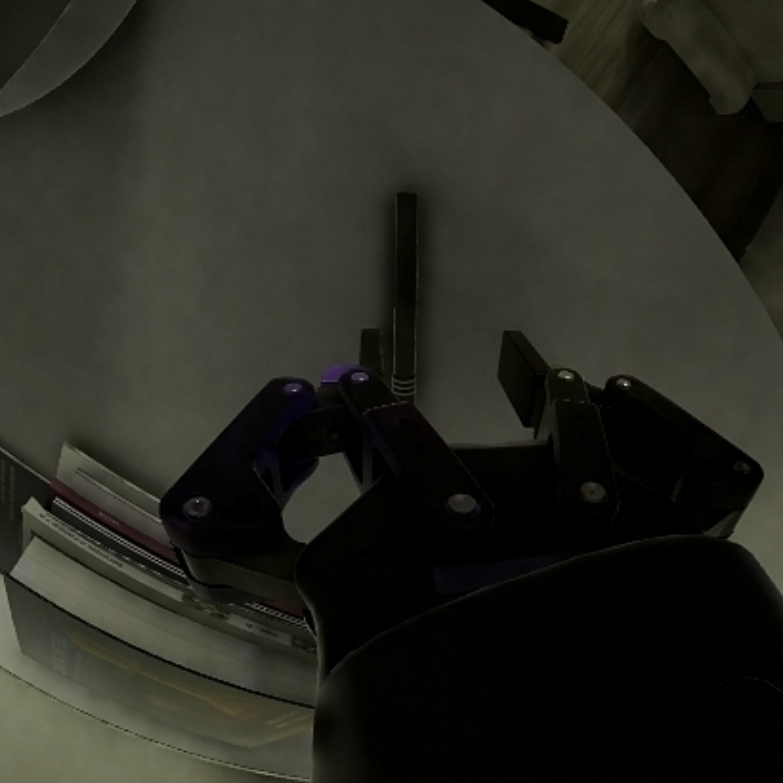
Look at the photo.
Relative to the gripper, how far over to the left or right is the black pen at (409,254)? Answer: 10 millimeters to the left
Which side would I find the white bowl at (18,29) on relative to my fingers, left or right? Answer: left
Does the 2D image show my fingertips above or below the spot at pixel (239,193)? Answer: below
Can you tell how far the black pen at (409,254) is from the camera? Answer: 178 millimeters
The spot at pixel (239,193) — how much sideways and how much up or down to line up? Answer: 83 millimeters to the left and 58 millimeters up
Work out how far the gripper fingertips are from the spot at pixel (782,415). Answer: 322 millimeters
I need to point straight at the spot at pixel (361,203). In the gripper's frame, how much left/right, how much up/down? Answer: 30 millimeters to the left and 52 millimeters up
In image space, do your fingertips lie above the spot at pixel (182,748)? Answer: yes
